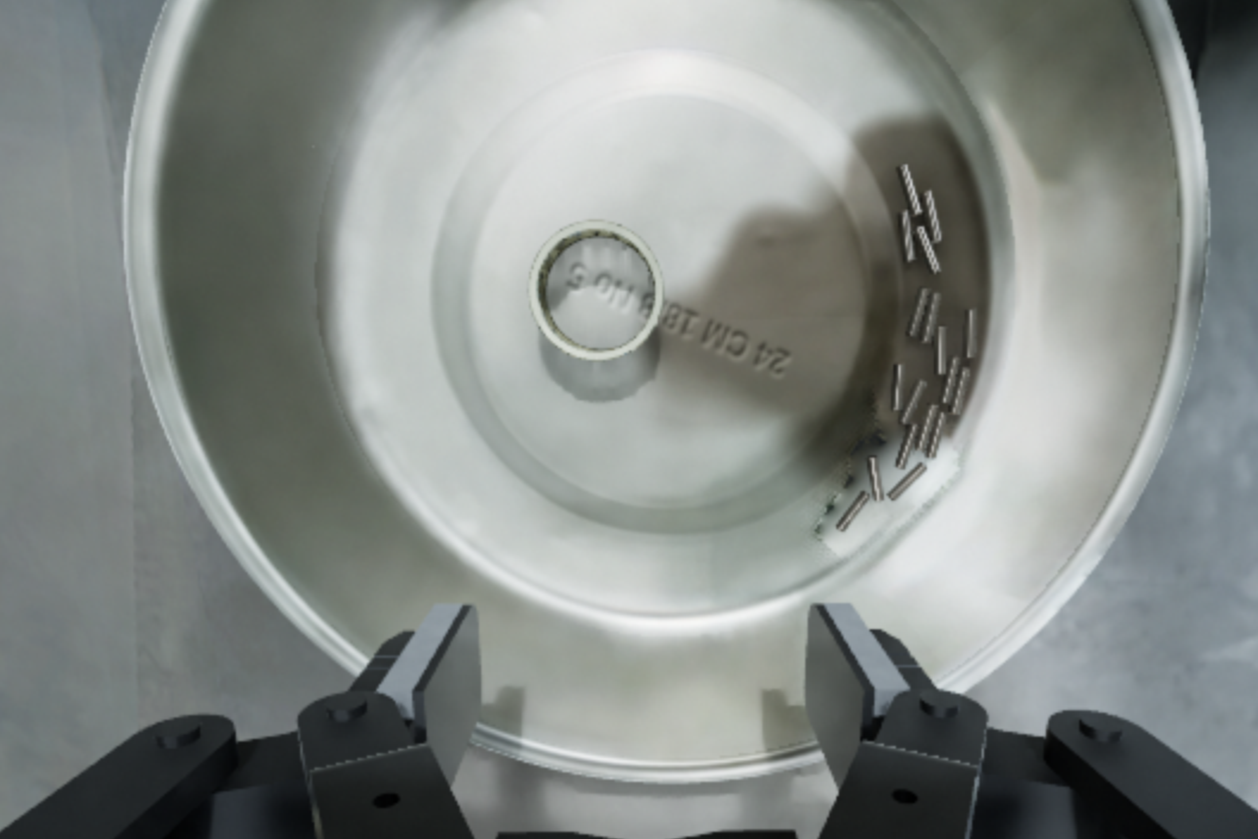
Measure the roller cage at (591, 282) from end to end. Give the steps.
Physical size: about 3.3 cm
Opposite edges: (564, 228), (626, 352)
Apparent size = sqrt((626 - 564)^2 + (352 - 228)^2) = 139 px
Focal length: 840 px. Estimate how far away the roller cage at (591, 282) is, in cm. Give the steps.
Depth = focal length * physical size / apparent size = 840 * 3.3 / 139 = 19.9 cm
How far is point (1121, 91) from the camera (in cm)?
18.4
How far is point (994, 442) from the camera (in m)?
0.230
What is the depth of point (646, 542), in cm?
24.5
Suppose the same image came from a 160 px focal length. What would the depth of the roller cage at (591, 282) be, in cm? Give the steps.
Depth = focal length * physical size / apparent size = 160 * 3.3 / 139 = 3.8 cm
